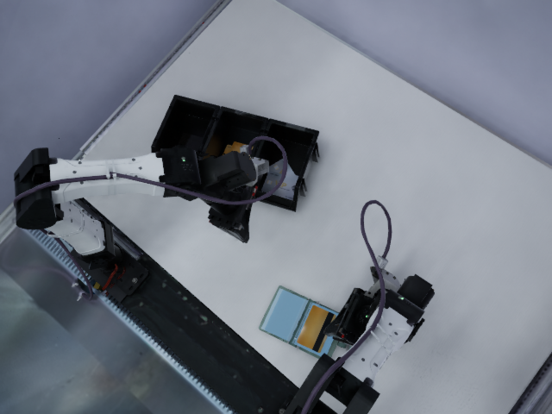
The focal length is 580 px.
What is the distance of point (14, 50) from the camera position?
1.193 metres

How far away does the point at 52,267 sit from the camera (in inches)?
53.76

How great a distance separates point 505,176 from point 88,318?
98.1 cm

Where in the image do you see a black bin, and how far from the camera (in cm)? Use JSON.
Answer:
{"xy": [299, 138], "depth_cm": 134.9}

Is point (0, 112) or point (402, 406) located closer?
point (402, 406)

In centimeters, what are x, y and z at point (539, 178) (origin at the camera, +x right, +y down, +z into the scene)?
(57.4, -6.3, 126.9)

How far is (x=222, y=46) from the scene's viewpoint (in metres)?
1.506

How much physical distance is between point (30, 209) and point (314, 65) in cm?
79.5

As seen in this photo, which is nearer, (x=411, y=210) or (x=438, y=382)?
(x=438, y=382)

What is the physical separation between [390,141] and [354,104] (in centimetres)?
12.9

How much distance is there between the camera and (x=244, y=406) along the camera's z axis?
3.906ft

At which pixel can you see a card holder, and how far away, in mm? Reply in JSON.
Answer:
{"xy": [288, 310], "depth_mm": 1245}

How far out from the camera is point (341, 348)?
47.64 inches

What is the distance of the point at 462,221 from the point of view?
126.2 centimetres

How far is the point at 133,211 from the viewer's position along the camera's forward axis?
1.385 metres

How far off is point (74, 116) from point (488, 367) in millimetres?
1109

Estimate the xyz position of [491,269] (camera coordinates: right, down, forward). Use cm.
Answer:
(45.0, 13.1, 121.9)

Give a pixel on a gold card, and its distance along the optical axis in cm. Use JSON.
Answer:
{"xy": [314, 338], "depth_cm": 120.9}

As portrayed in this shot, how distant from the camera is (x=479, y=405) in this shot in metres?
1.136

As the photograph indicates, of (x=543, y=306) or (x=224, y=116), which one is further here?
(x=224, y=116)
